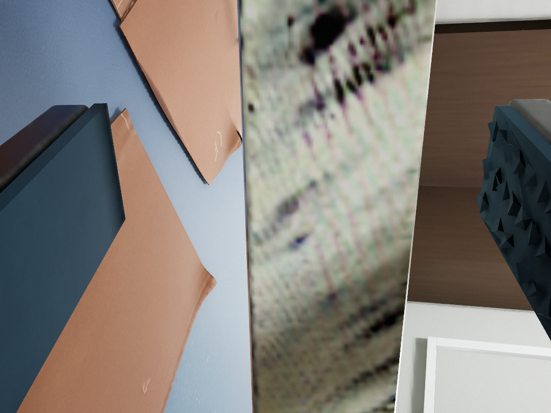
- What side-to-side motion aligns the claw with the surface at (x=133, y=141) in inches?
- 4.3 in to the left
- What is the distance that the fingertips are from the surface at (x=148, y=121) in inches?
- roughly 13.5 in
- Is the surface at (x=152, y=42) left or right of the gripper, and by how much in inches?
- 4.0 in to the left
- Estimate how much forward motion is left before the fingertips draw even with the surface at (x=152, y=42). [inches]
- roughly 12.9 in
- How much approach distance remains between the fingertips and the surface at (x=133, y=141) in inches?
- roughly 11.1 in
